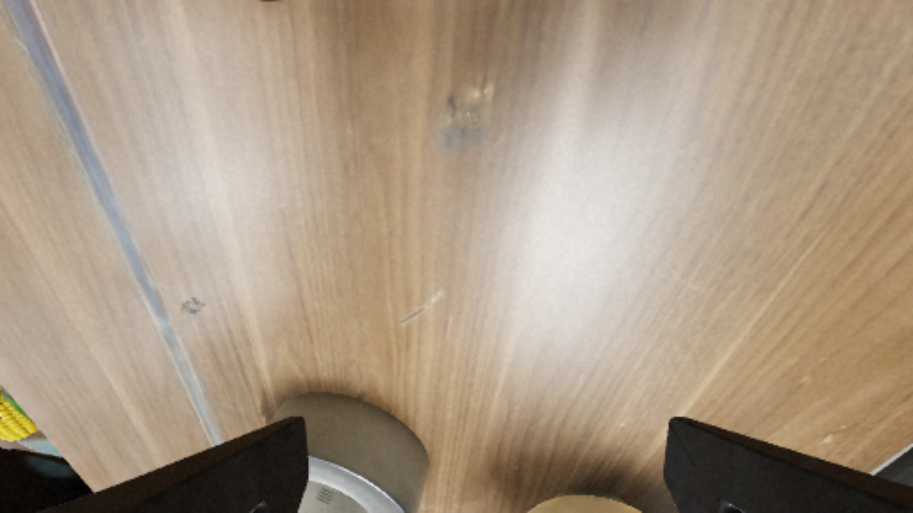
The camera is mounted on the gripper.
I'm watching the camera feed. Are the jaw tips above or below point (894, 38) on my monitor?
below
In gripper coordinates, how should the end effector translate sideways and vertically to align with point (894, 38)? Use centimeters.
right by 13.3 cm and up by 9.9 cm
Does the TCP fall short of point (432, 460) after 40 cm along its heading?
no
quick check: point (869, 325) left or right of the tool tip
right
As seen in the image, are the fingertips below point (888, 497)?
no
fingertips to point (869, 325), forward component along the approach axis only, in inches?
around 3.5 in
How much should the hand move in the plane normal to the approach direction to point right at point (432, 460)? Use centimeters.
left by 2.6 cm and down by 16.6 cm
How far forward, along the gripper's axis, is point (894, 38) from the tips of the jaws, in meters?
around 0.059 m
